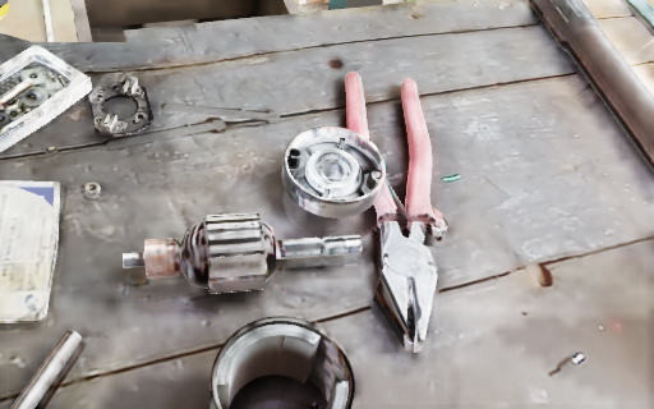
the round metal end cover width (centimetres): 5.6
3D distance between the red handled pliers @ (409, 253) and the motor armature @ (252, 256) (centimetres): 9.1
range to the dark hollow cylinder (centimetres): 30.4
